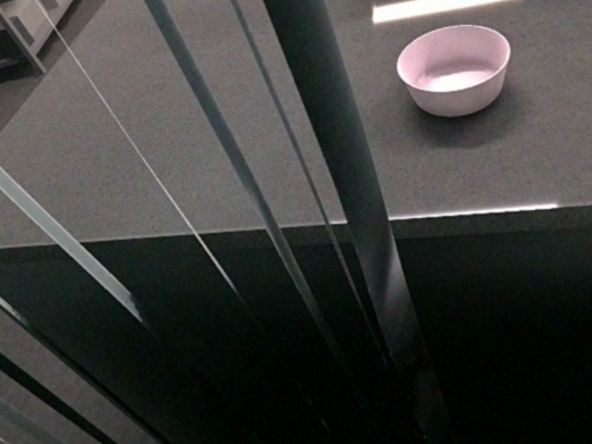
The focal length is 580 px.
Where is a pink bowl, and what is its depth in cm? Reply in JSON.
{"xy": [463, 70], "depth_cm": 68.0}
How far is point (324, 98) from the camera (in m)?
0.367
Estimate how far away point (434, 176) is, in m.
0.577
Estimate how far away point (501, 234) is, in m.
0.575
